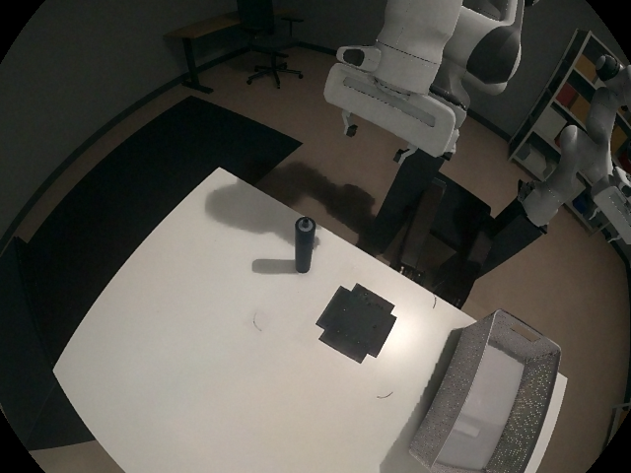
From the lens, the grey container at x=478, y=363 is about thirty-five centimetres away.
The distance of the grey container at x=478, y=363 from the black cylinder at x=301, y=261 is about forty centimetres.
Looking through the camera, the black cylinder at x=301, y=261 is about forty-eight centimetres away.
For the spot at x=392, y=193 versus the spot at x=260, y=385, the deeper object is the spot at x=392, y=193.
A straight line from the spot at x=338, y=425 to the spot at x=383, y=62 would be sixty centimetres long.
Of the spot at x=422, y=322 and the spot at x=383, y=62, the one sitting further away is the spot at x=422, y=322.
